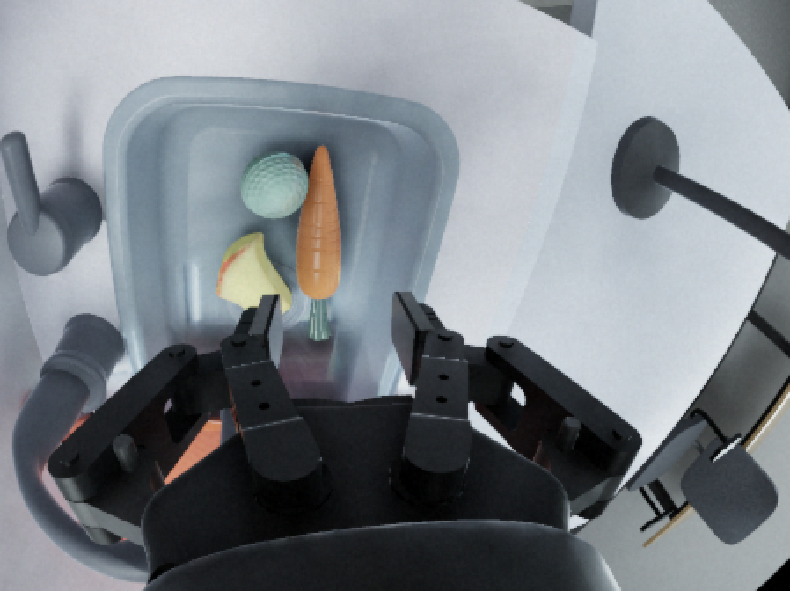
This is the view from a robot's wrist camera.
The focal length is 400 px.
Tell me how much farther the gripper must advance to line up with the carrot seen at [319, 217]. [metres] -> 0.095
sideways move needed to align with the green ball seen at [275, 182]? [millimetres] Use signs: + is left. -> 30
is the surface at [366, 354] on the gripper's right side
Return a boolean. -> true
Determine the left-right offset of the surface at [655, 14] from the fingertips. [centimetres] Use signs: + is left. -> -21.8
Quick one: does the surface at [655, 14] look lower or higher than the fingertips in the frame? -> higher
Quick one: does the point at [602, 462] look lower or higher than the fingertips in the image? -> lower
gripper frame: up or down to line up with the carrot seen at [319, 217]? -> up
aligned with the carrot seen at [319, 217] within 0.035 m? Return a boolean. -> true
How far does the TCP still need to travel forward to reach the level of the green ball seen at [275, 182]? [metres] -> 0.074
